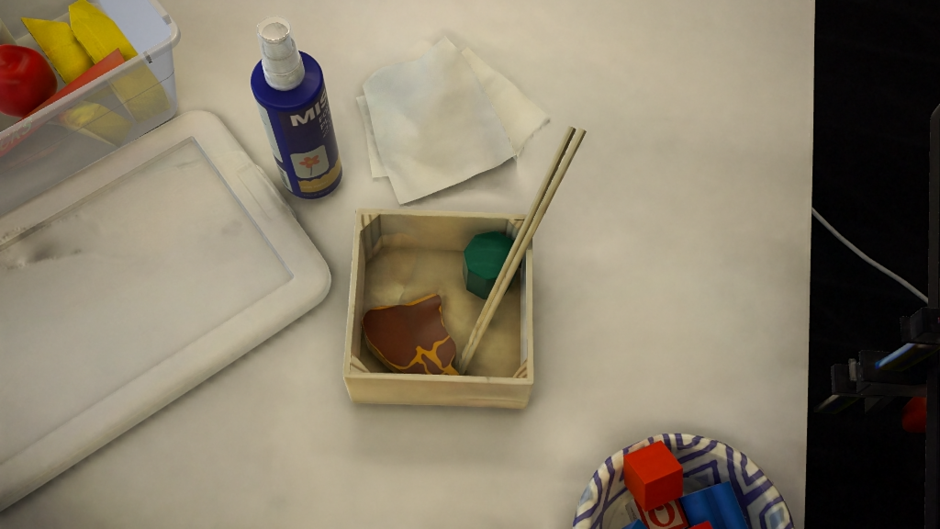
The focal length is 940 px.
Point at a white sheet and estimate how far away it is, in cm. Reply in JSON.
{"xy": [411, 125], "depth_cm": 77.3}
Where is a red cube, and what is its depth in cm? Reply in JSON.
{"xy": [655, 485], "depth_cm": 63.2}
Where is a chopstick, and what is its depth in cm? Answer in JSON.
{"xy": [508, 264], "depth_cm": 69.6}
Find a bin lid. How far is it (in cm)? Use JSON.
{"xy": [150, 276], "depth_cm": 73.6}
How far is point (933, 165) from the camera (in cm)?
64.7
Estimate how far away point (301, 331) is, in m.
0.730
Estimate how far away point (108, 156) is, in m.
0.773
